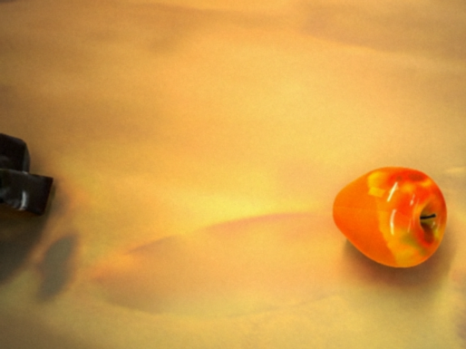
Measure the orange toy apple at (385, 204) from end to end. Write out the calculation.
Real size ≈ 8.2 cm
Endpoints: (358, 177), (433, 252)
Apparent size = √((433 − 358)² + (252 − 177)²) = 106 px
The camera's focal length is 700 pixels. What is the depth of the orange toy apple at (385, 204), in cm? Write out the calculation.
Depth = focal length × real size / apparent size = 700 × 8.2 / 106 = 54.2 cm
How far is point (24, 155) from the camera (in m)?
0.699
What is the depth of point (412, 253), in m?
0.528
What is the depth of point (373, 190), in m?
0.532
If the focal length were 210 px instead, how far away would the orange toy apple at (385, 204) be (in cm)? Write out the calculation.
Depth = focal length × real size / apparent size = 210 × 8.2 / 106 = 16.2 cm
